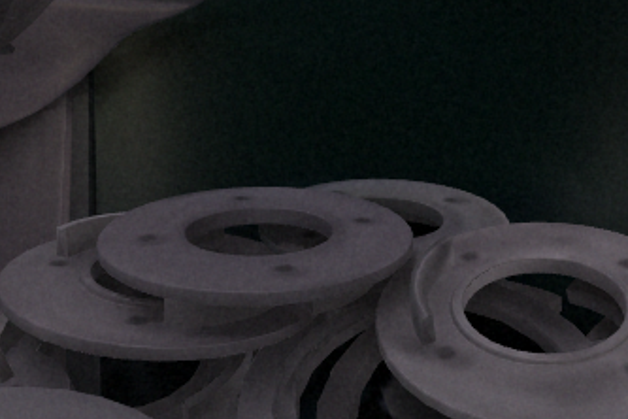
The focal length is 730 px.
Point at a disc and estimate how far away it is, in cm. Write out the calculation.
Position in the image: (170, 225)
Opposite edges: (99, 232), (406, 260)
Size in the image = sqrt((406 - 99)**2 + (260 - 232)**2) = 308 px
Physical size ~ 4.5 cm
Depth = focal length * physical size / size in the image = 730 * 4.5 / 308 = 10.7 cm
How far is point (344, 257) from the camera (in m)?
0.100
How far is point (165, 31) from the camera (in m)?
0.234
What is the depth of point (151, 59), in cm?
21.5
